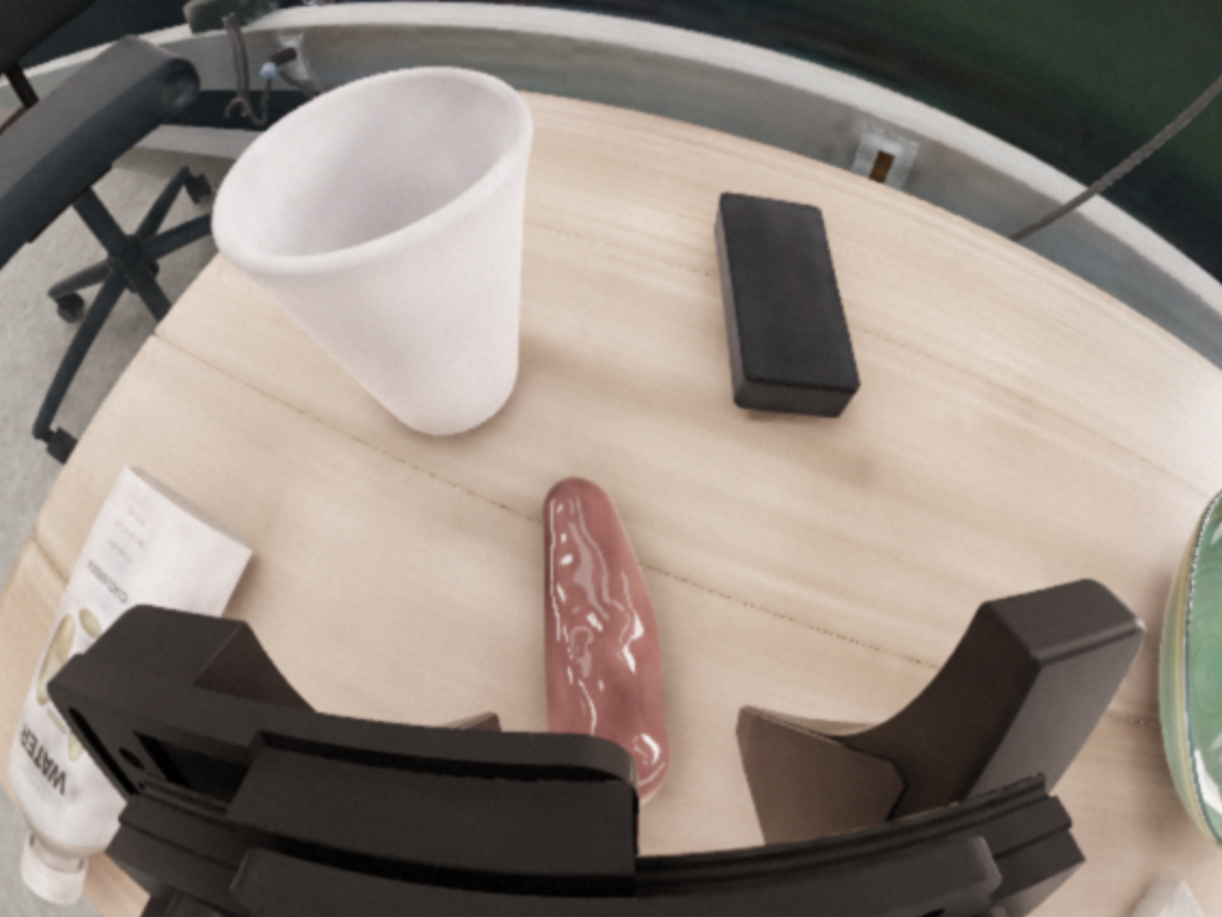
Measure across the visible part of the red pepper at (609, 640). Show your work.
Actual size ≈ 4.0 cm
Edges: (544, 647), (660, 636)
Size in pixels = √((660 - 544)² + (647 - 636)²) = 117 px
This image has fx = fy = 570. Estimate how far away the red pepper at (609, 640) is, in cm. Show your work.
Distance from the camera = focal length × actual size / size in pixels = 570 × 4.0 / 117 = 19.5 cm
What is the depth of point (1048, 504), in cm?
22.4
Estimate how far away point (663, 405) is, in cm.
25.4
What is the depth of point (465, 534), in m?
0.227
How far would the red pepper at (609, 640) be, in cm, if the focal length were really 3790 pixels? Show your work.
Distance from the camera = focal length × actual size / size in pixels = 3790 × 4.0 / 117 = 129.6 cm
